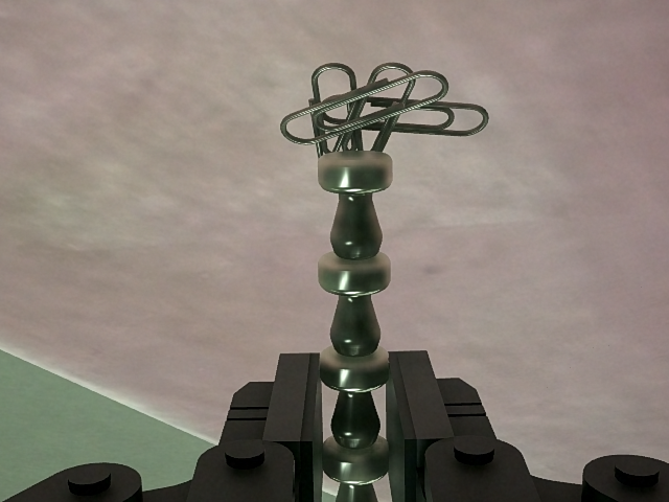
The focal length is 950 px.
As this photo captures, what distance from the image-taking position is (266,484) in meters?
0.111

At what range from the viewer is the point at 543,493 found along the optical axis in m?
0.118

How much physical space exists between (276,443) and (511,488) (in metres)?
0.030

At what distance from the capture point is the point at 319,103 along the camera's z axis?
14.4 centimetres

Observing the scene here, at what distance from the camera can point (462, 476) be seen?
11.2cm

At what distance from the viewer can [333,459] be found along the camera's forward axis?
15.5 centimetres

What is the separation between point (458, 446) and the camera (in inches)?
4.58

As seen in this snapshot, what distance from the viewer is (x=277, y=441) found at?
12.4 cm

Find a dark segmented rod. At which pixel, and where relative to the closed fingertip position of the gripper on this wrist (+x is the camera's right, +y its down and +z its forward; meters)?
(352, 460), offset (0.000, 0.006, -0.002)

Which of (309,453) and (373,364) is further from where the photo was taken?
(373,364)

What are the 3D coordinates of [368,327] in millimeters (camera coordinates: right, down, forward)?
(5, 12, 150)

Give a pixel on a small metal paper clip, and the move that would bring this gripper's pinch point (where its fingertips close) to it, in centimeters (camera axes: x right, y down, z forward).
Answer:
[356, 92], offset (0.0, -5.2, -1.5)

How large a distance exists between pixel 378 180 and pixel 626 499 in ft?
0.193

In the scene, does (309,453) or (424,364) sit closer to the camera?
(309,453)

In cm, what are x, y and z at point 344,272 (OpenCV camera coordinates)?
(0.2, 0.3, 14.6)

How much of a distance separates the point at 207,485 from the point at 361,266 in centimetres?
4.7

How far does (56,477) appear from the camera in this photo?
11.3 centimetres
